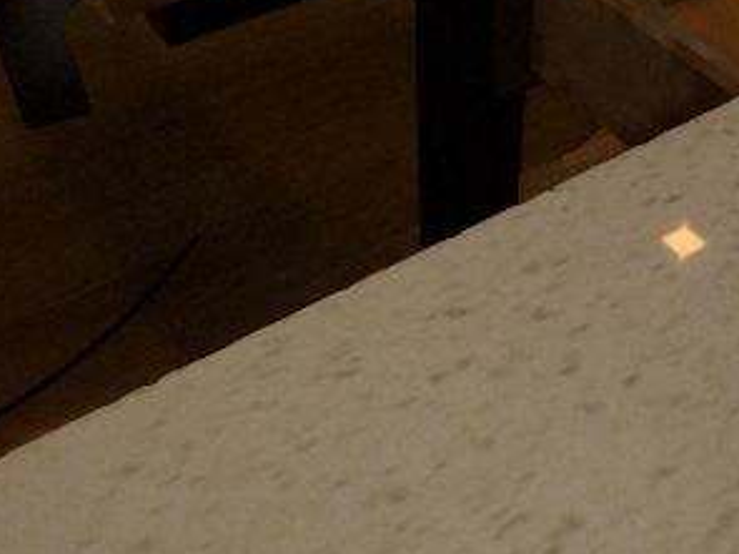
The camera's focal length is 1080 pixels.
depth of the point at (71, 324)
150.0 cm
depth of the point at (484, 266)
26.9 cm
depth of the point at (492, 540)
21.8 cm
